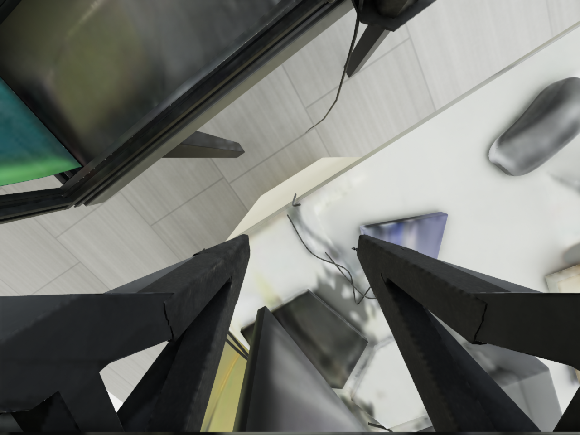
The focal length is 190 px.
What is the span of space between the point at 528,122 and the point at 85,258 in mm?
1715

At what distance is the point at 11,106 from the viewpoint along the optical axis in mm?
183

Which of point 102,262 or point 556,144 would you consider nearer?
point 556,144

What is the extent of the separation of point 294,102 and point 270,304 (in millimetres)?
859

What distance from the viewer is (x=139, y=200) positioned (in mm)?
994

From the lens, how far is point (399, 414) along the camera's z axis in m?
0.373

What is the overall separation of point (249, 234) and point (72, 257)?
1459 mm

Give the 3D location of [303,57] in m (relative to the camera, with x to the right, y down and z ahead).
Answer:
(0.058, -0.676, 0.808)

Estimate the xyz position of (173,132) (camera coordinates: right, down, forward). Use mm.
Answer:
(-135, -98, 220)

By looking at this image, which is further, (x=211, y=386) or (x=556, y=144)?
(x=556, y=144)

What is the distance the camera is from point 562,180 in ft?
0.815

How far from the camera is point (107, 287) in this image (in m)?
1.152

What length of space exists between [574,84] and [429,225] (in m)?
0.191

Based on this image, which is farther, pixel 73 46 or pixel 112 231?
pixel 112 231

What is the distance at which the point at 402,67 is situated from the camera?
0.818 m

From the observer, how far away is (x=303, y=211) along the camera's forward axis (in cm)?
26.1

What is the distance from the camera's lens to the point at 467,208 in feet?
0.853

